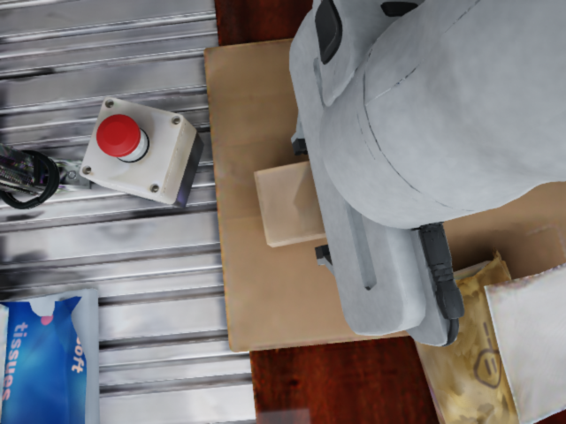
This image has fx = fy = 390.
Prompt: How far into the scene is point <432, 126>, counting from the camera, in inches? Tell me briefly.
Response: That's 5.0 inches.

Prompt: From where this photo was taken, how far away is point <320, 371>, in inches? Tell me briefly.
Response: Roughly 13.8 inches.

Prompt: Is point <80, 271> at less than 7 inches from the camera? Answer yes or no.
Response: No.

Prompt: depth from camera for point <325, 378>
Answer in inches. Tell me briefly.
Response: It's about 13.7 inches away.

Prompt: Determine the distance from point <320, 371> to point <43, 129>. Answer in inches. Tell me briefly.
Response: Approximately 14.2 inches.

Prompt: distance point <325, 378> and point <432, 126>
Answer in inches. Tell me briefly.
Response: It comes to 11.2 inches.

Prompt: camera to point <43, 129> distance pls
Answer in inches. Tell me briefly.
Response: Approximately 15.5 inches.

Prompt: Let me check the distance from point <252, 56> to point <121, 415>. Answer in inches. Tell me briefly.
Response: Approximately 14.1 inches.

